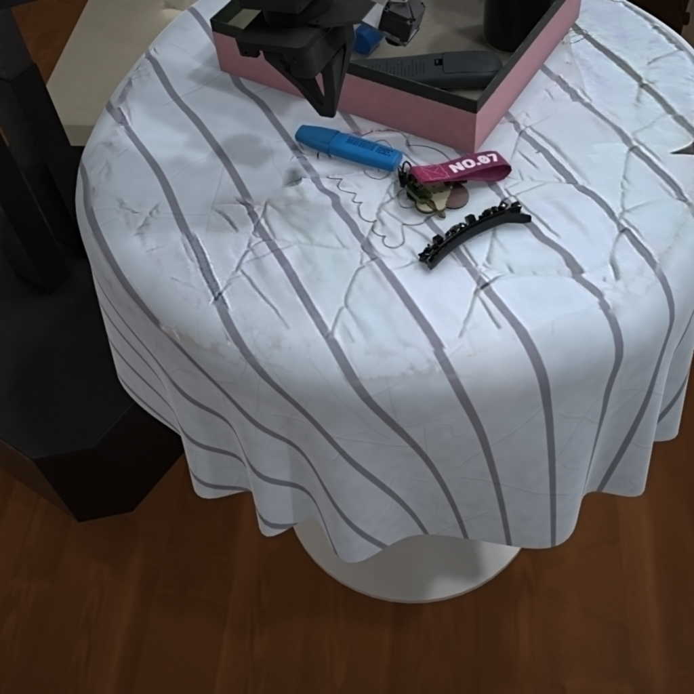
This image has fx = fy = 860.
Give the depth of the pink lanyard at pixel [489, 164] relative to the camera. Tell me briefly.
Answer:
It's about 74.4 cm away.
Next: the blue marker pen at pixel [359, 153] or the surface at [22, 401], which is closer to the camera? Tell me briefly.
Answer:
Should be the blue marker pen at pixel [359, 153].
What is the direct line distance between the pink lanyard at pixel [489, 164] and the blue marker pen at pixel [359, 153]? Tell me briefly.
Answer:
It comes to 11.6 cm.
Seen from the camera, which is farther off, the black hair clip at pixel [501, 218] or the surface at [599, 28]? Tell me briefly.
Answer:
The surface at [599, 28], by depth.
